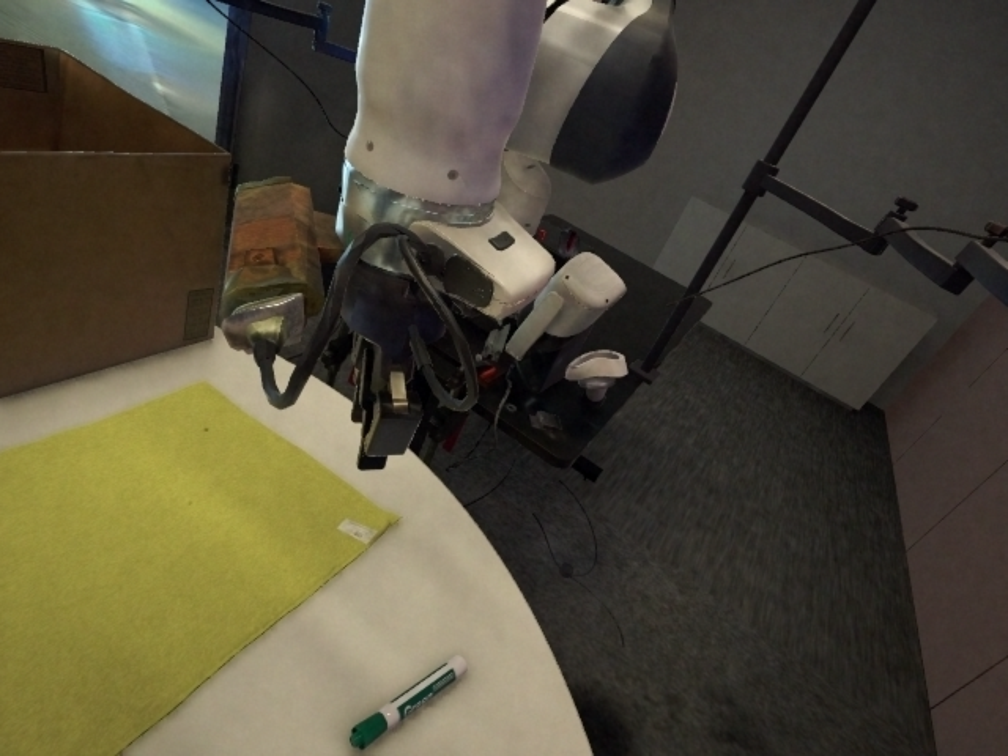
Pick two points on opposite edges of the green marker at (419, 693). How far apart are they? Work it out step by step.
Physical size ≈ 8.9 cm
Endpoints: (386, 718), (464, 660)
Size in the image = √((464 - 386)² + (718 - 660)²) = 97 px
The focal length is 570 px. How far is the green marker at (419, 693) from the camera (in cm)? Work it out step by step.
Depth = focal length · physical size / size in the image = 570 · 8.9 / 97 = 52.3 cm
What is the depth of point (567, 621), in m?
1.545
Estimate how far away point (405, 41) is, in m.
0.251
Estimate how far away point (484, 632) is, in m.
0.591
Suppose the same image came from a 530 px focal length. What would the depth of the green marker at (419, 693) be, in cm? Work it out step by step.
Depth = focal length · physical size / size in the image = 530 · 8.9 / 97 = 48.6 cm
